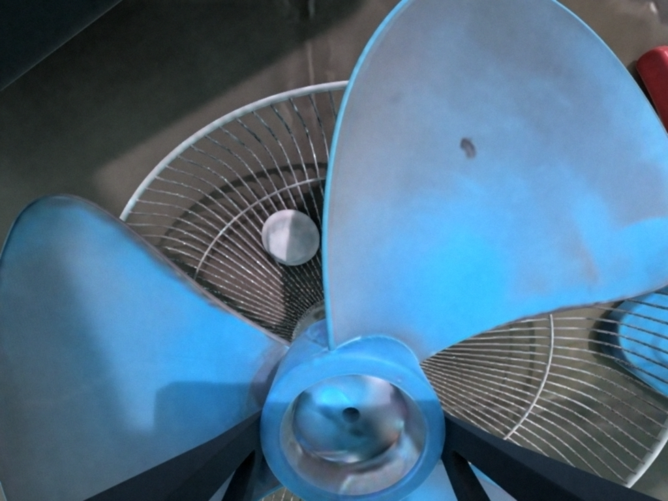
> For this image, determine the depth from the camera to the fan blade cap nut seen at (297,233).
Approximately 0.161 m.
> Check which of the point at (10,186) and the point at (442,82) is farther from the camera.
The point at (10,186), I'd say.
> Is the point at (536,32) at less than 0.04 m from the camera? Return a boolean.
false
